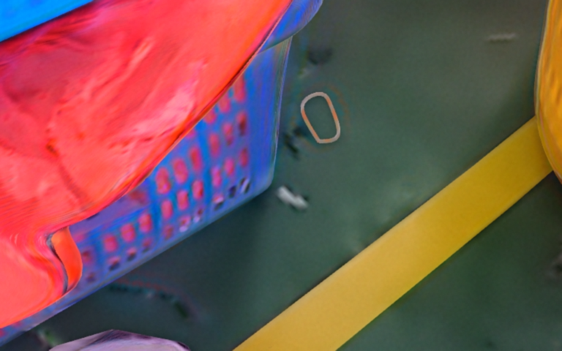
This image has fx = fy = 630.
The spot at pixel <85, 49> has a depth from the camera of 28 cm.
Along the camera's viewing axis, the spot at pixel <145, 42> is 29 cm out.
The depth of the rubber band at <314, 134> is 59 cm.
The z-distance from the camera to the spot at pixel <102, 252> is 46 cm.
